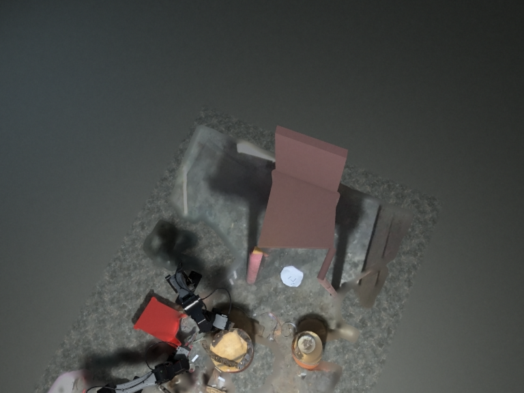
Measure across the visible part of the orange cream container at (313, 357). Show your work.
Real size: about 15.2 cm
Edges: (291, 350), (322, 350)
Size in pixels = 322 - 291 = 31 px
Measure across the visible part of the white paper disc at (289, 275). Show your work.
Real size: about 12.3 cm
Edges: (281, 271), (301, 281)
Size in pixels = sqrt((301 - 281)^2 + (281 - 271)^2) = 22 px
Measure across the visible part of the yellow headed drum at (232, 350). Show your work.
Real size: about 18.2 cm
Edges: (215, 353), (253, 348)
Size in pixels = sqrt((253 - 215)^2 + (353 - 348)^2) = 38 px
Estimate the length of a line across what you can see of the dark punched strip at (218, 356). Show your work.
Real size: about 18.8 cm
Edges: (200, 343), (233, 367)
Size in pixels = sqrt((233 - 200)^2 + (367 - 343)^2) = 41 px
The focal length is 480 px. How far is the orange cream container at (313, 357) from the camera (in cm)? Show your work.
Distance = focal length * real size / size in pixels = 480 * 15.2 / 31 = 235.4 cm
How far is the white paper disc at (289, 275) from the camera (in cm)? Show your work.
Distance = focal length * real size / size in pixels = 480 * 12.3 / 22 = 268.4 cm
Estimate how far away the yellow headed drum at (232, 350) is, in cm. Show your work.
Distance = focal length * real size / size in pixels = 480 * 18.2 / 38 = 229.9 cm
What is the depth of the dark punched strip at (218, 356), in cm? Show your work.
Distance = focal length * real size / size in pixels = 480 * 18.8 / 41 = 220.1 cm
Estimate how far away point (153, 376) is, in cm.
220.3
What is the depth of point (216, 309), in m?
2.211
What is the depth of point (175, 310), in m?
2.568
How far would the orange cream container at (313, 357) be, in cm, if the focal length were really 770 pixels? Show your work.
Distance = focal length * real size / size in pixels = 770 * 15.2 / 31 = 377.5 cm
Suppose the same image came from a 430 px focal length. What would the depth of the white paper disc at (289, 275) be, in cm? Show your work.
Distance = focal length * real size / size in pixels = 430 * 12.3 / 22 = 240.4 cm
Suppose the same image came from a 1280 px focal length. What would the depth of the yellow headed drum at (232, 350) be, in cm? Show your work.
Distance = focal length * real size / size in pixels = 1280 * 18.2 / 38 = 613.1 cm
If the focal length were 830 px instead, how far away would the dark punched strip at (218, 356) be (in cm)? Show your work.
Distance = focal length * real size / size in pixels = 830 * 18.8 / 41 = 380.6 cm
